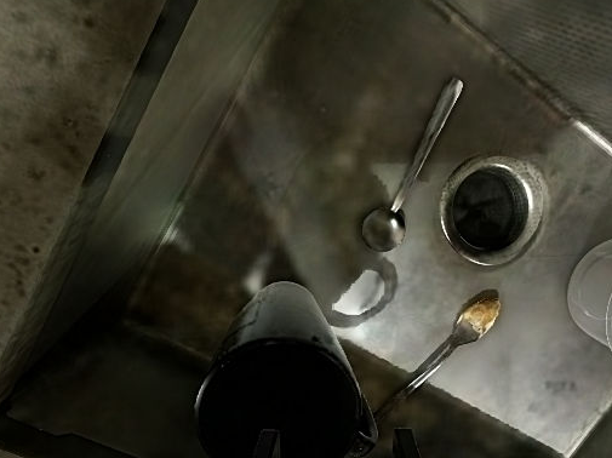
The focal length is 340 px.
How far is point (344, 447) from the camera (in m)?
0.19
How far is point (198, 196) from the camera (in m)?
0.30
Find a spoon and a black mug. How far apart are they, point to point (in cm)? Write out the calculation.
Spoon: at (387, 224), depth ≈ 32.6 cm
Black mug: at (279, 350), depth ≈ 31.4 cm
Gap across the image ≈ 15.5 cm
Depth gap = 32.6 − 31.4 = 1.2 cm
Total distance = √(gap across the image² + depth gap²) = √(15.5² + 1.2²) = 15.5 cm
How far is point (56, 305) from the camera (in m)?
0.20
